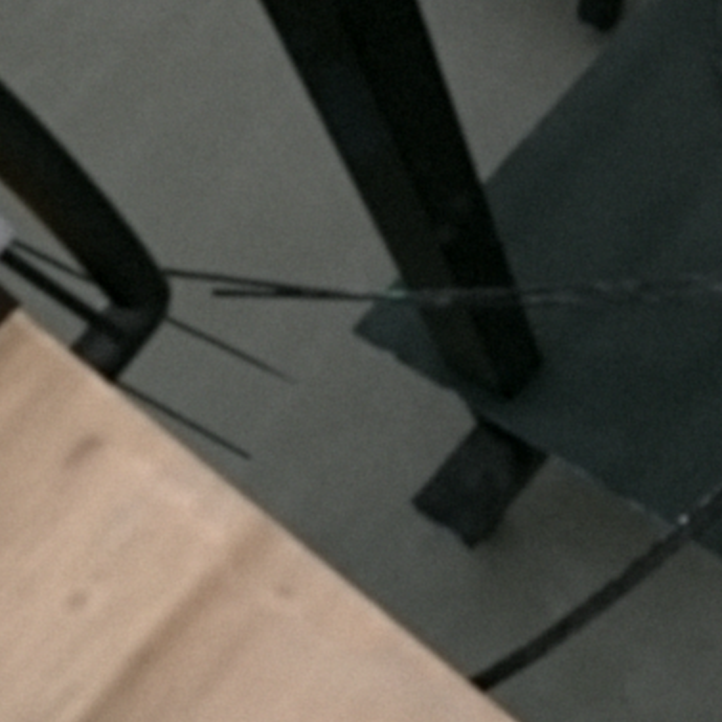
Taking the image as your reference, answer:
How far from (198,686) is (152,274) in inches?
6.49

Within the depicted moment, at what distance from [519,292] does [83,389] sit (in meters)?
0.289

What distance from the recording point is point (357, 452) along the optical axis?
1.134 m

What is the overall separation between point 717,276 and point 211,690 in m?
0.495

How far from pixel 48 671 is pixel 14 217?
1.358 metres

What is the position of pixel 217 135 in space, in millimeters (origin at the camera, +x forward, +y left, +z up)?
(1452, 188, 296)

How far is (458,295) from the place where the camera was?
487mm

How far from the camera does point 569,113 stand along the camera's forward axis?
3.294 ft

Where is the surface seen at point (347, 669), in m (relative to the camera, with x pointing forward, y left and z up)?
(0.208, 0.003, -0.063)

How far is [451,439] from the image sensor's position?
3.622 feet

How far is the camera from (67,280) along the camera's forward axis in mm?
1407

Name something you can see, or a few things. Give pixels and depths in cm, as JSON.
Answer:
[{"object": "wheeled stand", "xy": [636, 263], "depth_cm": 89.8}]

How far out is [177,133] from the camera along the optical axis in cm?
147.9

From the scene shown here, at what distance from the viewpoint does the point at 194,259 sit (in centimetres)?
135.3

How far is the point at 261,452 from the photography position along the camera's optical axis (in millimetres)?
1174
